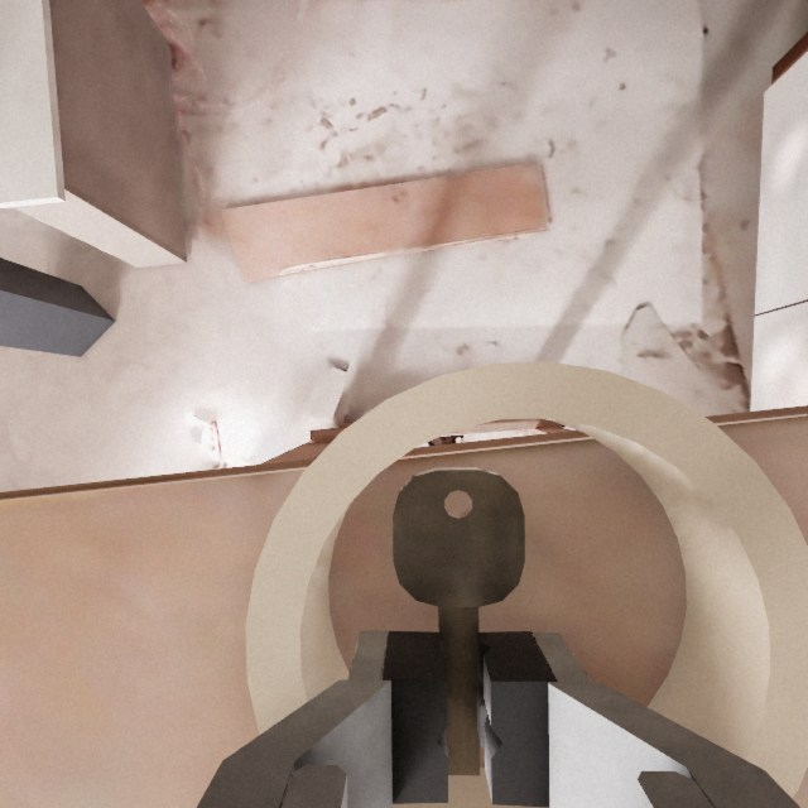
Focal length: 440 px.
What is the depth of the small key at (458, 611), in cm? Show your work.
True size ≈ 5.4 cm
Edge pixels: (458, 467), (458, 774)
Size in the image = 774 - 467 = 307 px
Distance = focal length * true size / size in the image = 440 * 5.4 / 307 = 7.7 cm
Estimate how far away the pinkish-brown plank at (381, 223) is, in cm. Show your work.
True size ≈ 84.1 cm
Edge pixels: (232, 246), (545, 198)
Size in the image = sqrt((545 - 232)^2 + (246 - 198)^2) = 317 px
Distance = focal length * true size / size in the image = 440 * 84.1 / 317 = 116.7 cm
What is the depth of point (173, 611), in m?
0.095
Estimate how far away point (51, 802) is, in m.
0.097
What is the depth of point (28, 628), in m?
0.097
